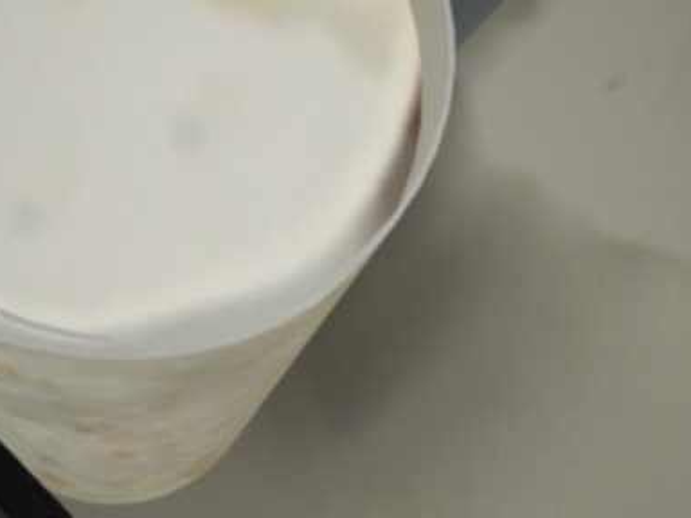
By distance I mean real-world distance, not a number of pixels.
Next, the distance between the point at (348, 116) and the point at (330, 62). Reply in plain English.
About 7 mm, straight-line.
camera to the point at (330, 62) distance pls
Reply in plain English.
Roughly 278 mm.
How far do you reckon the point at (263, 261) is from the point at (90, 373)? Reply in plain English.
Best guess: 29 mm.
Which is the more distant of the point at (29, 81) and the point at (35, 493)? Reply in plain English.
That would be the point at (35, 493).
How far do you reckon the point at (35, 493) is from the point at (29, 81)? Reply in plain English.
95 mm or so.
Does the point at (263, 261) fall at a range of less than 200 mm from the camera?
No
